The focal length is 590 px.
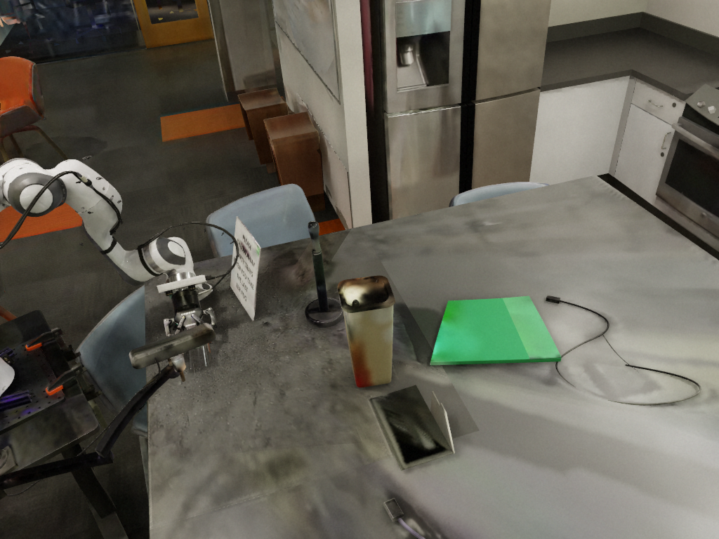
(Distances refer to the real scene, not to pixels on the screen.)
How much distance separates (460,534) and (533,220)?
125.6 centimetres

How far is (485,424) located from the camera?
145.1 centimetres

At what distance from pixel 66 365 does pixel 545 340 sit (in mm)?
1348

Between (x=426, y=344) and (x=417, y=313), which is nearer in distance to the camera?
(x=426, y=344)

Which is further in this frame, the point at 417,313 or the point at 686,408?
the point at 417,313

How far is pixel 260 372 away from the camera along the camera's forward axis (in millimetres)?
1638

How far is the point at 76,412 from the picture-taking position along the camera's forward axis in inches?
60.51

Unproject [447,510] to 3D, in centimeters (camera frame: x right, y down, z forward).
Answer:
(19.0, 52.1, 127.7)

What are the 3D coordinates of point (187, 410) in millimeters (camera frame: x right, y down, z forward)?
(-448, 369, 1545)

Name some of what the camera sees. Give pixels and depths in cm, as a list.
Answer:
- green folder (496,325): 170.8 cm

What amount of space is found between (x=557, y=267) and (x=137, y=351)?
1.33 metres

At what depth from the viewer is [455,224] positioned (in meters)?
2.17

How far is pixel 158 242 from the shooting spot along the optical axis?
166.8 cm

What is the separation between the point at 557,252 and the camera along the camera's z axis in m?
1.99

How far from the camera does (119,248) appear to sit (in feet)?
5.49

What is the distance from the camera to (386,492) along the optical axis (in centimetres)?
132.1

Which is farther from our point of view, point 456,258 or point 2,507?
point 2,507

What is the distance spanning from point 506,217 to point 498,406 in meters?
0.89
